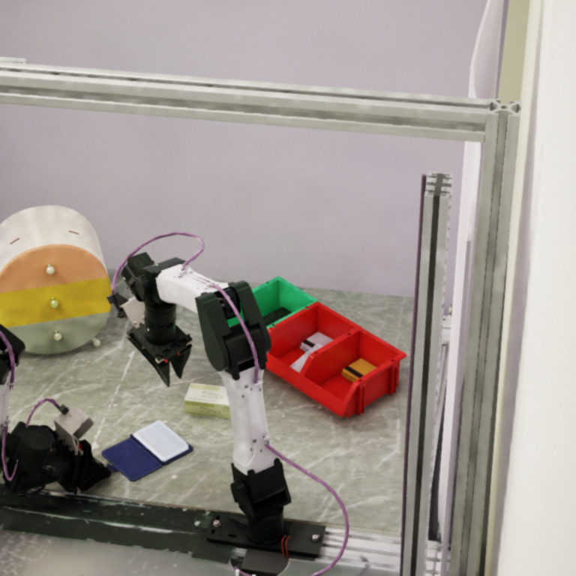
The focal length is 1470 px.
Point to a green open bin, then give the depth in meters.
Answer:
(284,293), 3.085 meters

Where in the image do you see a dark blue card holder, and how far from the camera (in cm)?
[157, 451], 273.0 cm

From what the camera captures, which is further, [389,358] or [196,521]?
[389,358]

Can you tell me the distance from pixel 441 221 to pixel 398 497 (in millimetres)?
976

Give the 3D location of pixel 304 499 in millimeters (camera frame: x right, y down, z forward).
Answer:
(30, 381, 2644)

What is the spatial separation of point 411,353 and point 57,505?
959mm

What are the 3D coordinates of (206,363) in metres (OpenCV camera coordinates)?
(-0.165, 0.153, 2.978)

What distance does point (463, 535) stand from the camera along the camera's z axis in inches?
84.31

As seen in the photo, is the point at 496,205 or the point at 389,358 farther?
the point at 389,358

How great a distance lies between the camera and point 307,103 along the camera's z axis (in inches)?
69.92

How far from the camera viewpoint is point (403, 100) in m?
1.784

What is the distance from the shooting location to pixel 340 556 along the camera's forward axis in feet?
7.977

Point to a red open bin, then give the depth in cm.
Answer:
(316,370), 288.3 cm

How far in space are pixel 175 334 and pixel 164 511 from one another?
1.057 feet

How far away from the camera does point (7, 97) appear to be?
184.5cm

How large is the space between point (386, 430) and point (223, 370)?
20.93 inches

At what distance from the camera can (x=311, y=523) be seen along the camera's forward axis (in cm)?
260.1

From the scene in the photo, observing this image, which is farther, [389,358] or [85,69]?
[389,358]

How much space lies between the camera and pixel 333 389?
2.899m

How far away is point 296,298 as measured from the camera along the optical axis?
3.058m
